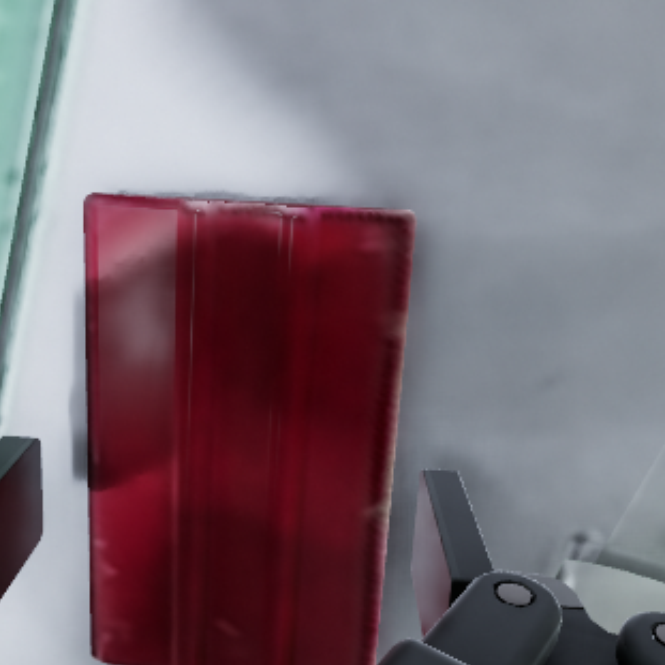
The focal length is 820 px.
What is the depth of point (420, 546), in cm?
14.5
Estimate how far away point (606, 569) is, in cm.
16.5
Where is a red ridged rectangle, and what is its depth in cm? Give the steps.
Position in the image: (225, 358)
Edge pixels: (88, 434), (395, 451)
Size in the image = √((395 - 88)² + (451 - 434)²) = 307 px
True size ≈ 6.2 cm
Distance = focal length × true size / size in the image = 820 × 6.2 / 307 = 16.6 cm
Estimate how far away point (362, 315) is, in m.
0.15
